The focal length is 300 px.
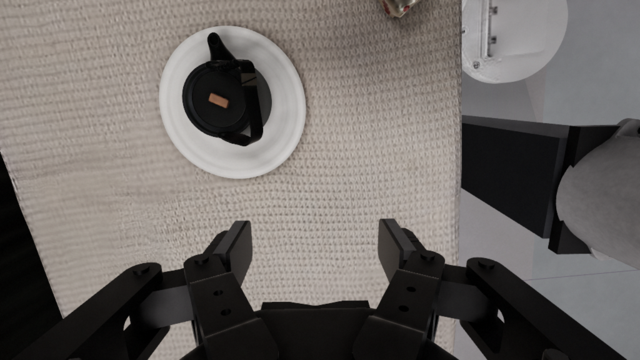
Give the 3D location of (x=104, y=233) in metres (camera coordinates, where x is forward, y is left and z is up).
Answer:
(0.425, 0.302, -0.075)

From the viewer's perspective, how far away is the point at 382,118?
1.249 feet

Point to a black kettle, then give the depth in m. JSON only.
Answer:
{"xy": [255, 109], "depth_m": 0.280}

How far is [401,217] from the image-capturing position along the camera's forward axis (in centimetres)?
41.2

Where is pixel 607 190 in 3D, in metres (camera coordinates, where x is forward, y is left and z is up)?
(0.339, -0.321, -0.012)

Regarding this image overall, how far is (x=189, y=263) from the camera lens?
10.7cm

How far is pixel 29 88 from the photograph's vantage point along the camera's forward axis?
0.38 m

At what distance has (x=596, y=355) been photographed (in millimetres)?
67

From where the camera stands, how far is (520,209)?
18.46 inches

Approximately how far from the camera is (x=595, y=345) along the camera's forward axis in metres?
0.07

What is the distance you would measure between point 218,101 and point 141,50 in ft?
0.46

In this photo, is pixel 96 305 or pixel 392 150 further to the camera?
pixel 392 150

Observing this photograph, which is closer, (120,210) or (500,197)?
(120,210)

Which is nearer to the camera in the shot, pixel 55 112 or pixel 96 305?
pixel 96 305

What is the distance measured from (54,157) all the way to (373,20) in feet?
1.45

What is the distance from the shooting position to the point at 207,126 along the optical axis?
33.5 cm

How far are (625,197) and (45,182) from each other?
0.70m
